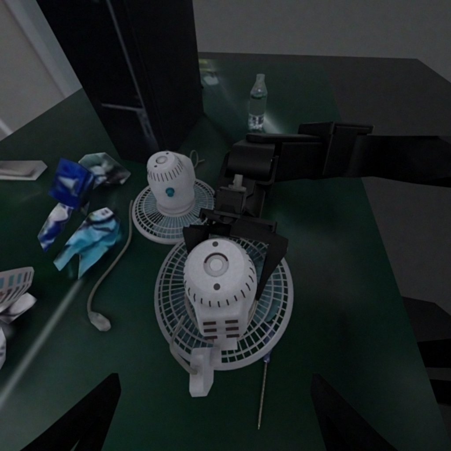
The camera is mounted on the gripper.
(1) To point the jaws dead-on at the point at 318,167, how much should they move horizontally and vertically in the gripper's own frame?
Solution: Slide 19 centimeters to the right and 12 centimeters up.
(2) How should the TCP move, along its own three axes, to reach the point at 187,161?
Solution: The hand-frame displacement from the fingertips to the point at 187,161 is 8 centimeters to the left, 14 centimeters up and 37 centimeters forward.
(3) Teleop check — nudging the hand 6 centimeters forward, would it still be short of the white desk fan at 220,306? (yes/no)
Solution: Yes
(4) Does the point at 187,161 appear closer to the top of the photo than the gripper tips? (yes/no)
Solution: Yes.
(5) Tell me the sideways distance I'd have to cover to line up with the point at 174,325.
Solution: Something like 7 centimeters to the left.
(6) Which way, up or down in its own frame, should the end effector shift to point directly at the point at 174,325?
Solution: To aim directly at the point at 174,325, the end effector must shift, in its own frame, down.
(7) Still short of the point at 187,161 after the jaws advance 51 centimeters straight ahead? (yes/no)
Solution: No
